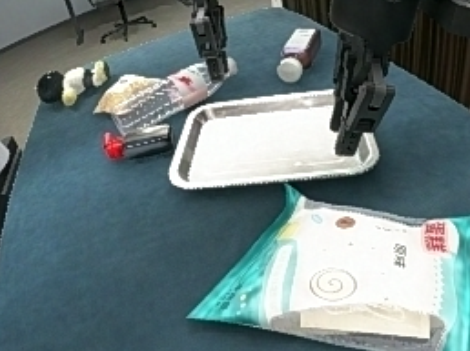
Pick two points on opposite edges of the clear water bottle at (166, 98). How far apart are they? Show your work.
Physical span ≈ 5.8 cm
Edge pixels: (158, 82), (174, 114)
Span in pixels = √((174 − 158)² + (114 − 82)²) = 36 px
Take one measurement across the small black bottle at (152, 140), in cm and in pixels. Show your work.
Physical span ≈ 8.0 cm
Edge pixels: (122, 147), (176, 136)
Span in pixels = √((176 − 122)² + (147 − 136)²) = 55 px
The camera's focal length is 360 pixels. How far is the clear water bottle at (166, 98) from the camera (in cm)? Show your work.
Distance from the camera = focal length × physical span ÷ span in pixels = 360 × 5.8 ÷ 36 = 58.0 cm
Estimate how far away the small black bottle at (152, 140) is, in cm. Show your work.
Distance from the camera = focal length × physical span ÷ span in pixels = 360 × 8.0 ÷ 55 = 52.4 cm
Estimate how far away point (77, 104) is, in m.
0.720
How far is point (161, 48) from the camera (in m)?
0.886
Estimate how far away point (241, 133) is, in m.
0.520
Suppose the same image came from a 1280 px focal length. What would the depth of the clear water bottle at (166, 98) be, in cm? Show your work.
Distance from the camera = focal length × physical span ÷ span in pixels = 1280 × 5.8 ÷ 36 = 206.2 cm
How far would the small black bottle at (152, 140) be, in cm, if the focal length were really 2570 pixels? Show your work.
Distance from the camera = focal length × physical span ÷ span in pixels = 2570 × 8.0 ÷ 55 = 373.8 cm
